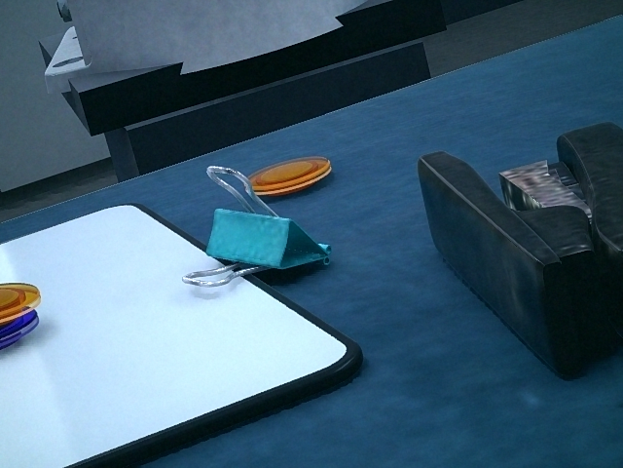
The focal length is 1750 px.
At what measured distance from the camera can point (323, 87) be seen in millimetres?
789

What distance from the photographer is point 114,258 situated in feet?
1.811

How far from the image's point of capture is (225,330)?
1.507 feet

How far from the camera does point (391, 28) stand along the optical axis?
0.801 meters

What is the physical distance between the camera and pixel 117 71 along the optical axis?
801 mm

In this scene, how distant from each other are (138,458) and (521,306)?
9.4 cm

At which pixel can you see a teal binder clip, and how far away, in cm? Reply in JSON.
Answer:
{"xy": [236, 244], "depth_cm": 50.6}

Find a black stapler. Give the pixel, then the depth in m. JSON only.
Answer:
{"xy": [558, 214], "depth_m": 0.411}

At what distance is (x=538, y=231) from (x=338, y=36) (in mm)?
405

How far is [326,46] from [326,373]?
1.317 ft

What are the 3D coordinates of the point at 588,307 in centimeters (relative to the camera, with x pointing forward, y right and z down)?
(38.6, 6.1, 1.6)

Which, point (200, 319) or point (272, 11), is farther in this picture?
point (272, 11)

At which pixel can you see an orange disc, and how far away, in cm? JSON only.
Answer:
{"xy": [317, 167], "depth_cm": 59.2}

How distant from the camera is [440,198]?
1.500 ft

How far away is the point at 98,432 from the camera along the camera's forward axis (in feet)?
1.351

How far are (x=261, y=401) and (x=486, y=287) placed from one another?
0.065 m

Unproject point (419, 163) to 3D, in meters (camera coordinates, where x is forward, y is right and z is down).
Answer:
(0.480, 0.029, -0.019)

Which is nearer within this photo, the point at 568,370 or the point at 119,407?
the point at 568,370

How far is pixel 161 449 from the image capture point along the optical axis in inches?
15.75

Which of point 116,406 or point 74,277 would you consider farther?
point 74,277
